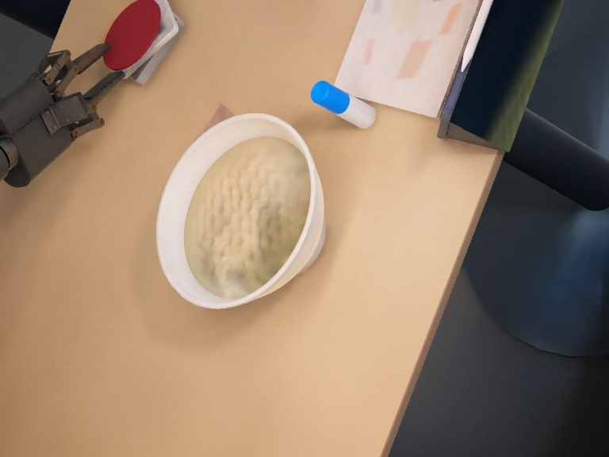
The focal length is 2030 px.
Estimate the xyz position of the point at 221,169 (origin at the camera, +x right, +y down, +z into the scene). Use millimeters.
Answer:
(-85, -61, 2084)

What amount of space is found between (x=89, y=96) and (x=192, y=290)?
31.7 cm

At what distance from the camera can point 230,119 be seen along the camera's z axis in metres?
2.064

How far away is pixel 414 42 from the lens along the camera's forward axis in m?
2.068

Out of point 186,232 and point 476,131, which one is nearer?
point 476,131

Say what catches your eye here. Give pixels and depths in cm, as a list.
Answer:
- white bowl (217, 205): 206.9 cm
- small gray box (145, 74): 229.9 cm
- white stylus (476, 36): 182.9 cm
- red round coaster (128, 31): 230.8 cm

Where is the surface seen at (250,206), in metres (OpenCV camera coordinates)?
(-0.054, -0.022, 2.040)

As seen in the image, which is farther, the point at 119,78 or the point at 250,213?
the point at 119,78

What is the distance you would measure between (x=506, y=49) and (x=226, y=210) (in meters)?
0.337

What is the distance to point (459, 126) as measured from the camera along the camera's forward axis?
190.9 centimetres

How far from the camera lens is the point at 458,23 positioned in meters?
2.036

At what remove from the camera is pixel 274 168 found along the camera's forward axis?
2.035 meters

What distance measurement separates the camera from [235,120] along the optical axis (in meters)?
2.060

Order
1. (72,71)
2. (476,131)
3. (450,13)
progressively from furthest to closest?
1. (72,71)
2. (450,13)
3. (476,131)

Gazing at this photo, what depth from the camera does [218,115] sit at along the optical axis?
2219 millimetres

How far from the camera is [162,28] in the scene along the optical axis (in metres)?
2.283

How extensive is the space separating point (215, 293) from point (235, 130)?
0.170 metres

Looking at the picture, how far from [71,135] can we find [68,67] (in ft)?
0.250
